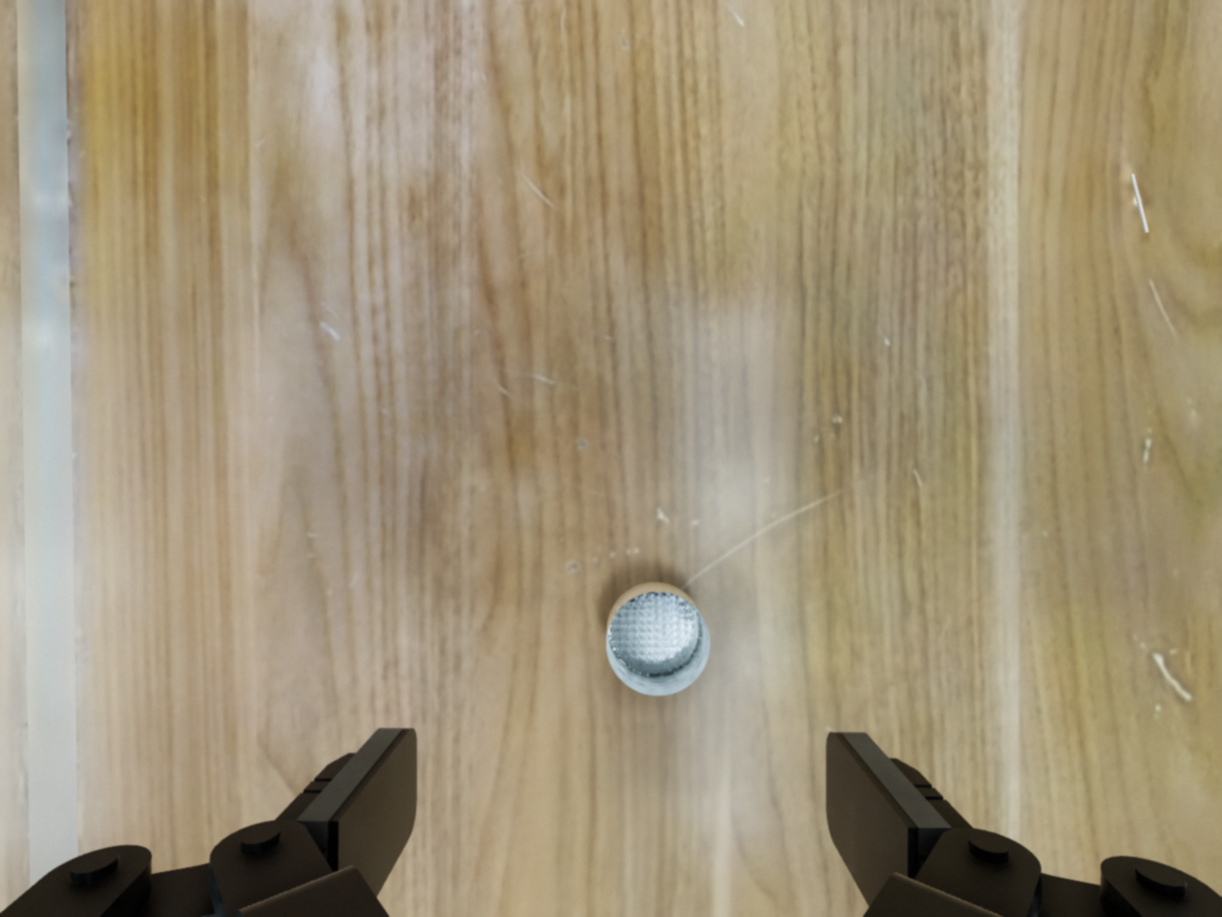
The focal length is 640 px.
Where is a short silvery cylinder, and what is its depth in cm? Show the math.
Position in the image: (636, 633)
Endpoints: (658, 581), (658, 695)
Span in pixels = 695 - 581 = 114 px
Real span: about 3.8 cm
Depth = focal length * real span / span in pixels = 640 * 3.8 / 114 = 21.3 cm
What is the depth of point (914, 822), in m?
0.10
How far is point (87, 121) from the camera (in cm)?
23.7
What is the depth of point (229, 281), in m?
0.24
